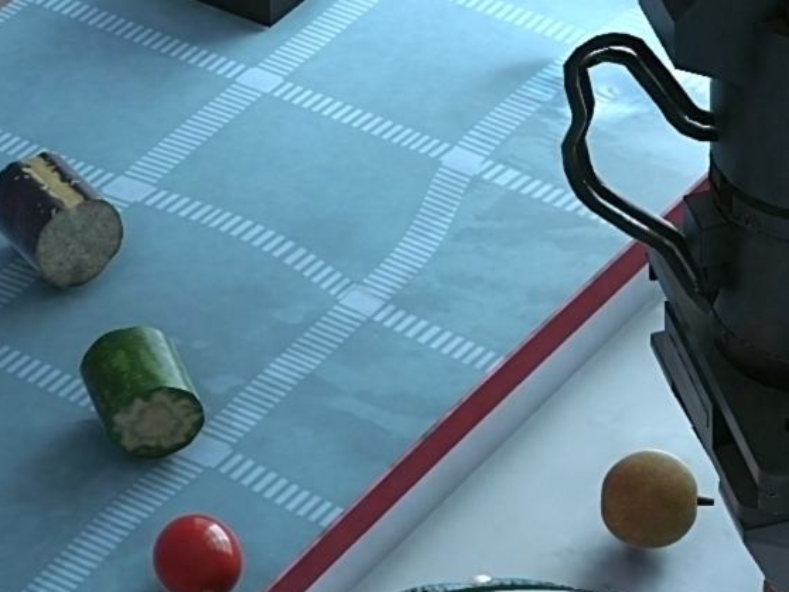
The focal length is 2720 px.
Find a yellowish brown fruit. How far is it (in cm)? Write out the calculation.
Position in the image: (638, 490)
Edges: (613, 536), (685, 464)
Size in pixels = √((685 - 613)² + (536 - 464)²) = 102 px
Real size ≈ 2.9 cm
Distance from the camera = focal length · real size / size in pixels = 2720 · 2.9 / 102 = 77.3 cm
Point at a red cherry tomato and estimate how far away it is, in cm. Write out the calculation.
Position in the image: (198, 558)
Edges: (152, 559), (242, 559)
Size in pixels = 242 - 152 = 90 px
Real size ≈ 2.6 cm
Distance from the camera = focal length · real size / size in pixels = 2720 · 2.6 / 90 = 78.6 cm
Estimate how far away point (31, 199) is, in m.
0.873
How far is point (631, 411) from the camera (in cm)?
83.8
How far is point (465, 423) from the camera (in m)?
0.802
